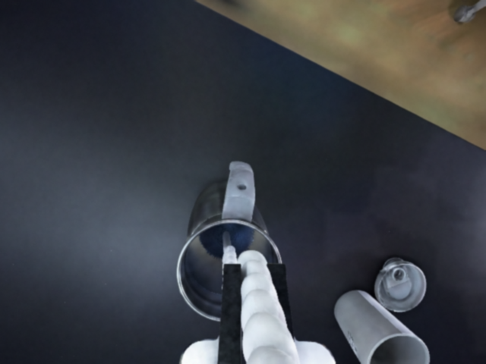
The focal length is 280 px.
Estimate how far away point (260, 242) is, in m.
0.342
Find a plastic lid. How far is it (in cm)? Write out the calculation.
Location: (406, 293)
Opposite edges: (389, 309), (412, 263)
Apparent size = √((412 − 389)² + (309 − 263)²) = 51 px
Actual size ≈ 8.8 cm
Distance = focal length × actual size / apparent size = 280 × 8.8 / 51 = 48.3 cm
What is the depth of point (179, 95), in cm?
42.5
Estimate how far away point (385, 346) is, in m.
0.435
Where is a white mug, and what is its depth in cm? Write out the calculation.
Location: (368, 326)
Opposite edges: (358, 360), (395, 317)
Apparent size = √((395 − 358)² + (360 − 317)²) = 57 px
Actual size ≈ 7.8 cm
Distance = focal length × actual size / apparent size = 280 × 7.8 / 57 = 38.3 cm
